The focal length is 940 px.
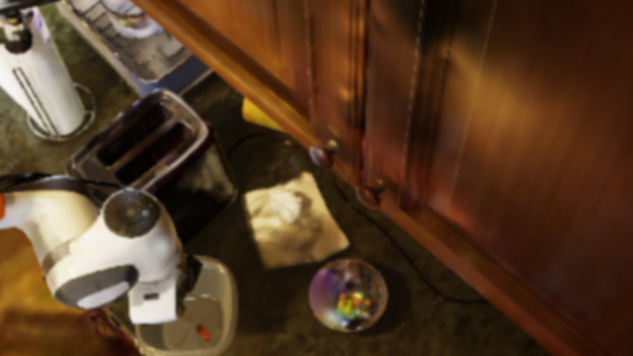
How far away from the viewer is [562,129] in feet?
2.173

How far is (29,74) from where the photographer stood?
4.957 ft

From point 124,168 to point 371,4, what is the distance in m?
0.782

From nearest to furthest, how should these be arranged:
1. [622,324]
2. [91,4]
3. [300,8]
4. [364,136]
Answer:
1. [622,324]
2. [300,8]
3. [364,136]
4. [91,4]

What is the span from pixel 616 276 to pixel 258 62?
1.400 ft

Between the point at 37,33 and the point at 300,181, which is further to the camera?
the point at 300,181

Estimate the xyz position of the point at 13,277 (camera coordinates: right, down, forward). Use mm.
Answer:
(-834, 275, 2535)

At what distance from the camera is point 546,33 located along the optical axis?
60.3cm

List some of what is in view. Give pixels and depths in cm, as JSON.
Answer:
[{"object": "beige napkin", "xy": [273, 234], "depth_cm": 157.2}, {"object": "small metal bowl", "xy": [348, 277], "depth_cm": 151.3}]

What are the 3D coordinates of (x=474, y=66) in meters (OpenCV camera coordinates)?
(0.114, -0.080, 0.696)

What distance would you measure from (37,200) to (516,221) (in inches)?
25.41

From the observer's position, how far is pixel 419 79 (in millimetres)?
754

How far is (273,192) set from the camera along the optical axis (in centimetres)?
157.9

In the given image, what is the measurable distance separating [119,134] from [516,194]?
32.95 inches

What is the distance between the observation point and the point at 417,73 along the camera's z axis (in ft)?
2.450

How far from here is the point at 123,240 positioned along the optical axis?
113.5 centimetres

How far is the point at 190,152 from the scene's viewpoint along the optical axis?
1441 mm

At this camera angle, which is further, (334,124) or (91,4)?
(91,4)
